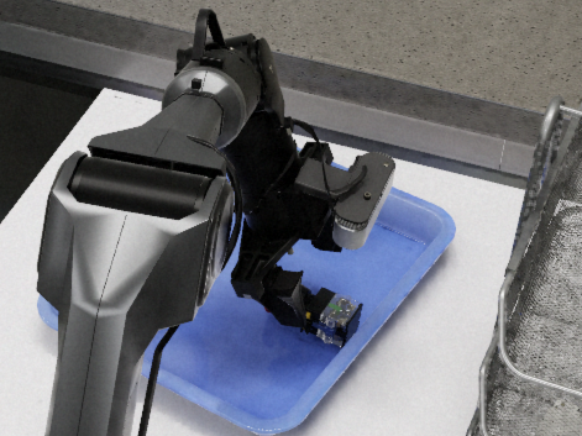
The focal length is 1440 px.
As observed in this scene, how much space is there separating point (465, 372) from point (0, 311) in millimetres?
392

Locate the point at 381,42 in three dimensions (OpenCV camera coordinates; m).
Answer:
(0.087, -0.169, 1.390)

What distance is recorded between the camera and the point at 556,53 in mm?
1392

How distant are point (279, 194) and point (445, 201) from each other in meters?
0.314

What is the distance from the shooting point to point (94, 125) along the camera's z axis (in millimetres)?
1420

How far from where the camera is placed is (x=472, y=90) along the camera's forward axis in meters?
1.337

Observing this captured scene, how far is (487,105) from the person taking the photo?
1330 mm

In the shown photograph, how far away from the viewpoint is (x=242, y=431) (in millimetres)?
1130

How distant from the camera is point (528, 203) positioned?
105.3cm

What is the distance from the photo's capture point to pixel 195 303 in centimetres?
78.0

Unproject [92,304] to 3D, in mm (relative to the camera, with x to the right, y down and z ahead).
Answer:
(-104, 45, 748)

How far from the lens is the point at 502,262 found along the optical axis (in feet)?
4.262

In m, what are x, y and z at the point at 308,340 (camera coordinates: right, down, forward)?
(0.014, 0.102, 1.205)

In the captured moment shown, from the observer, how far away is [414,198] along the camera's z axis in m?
1.308

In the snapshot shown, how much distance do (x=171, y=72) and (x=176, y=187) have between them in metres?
0.668

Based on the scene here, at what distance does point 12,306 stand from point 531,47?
55.7cm

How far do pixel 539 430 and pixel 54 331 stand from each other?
409 millimetres

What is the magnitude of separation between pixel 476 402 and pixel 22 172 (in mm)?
656
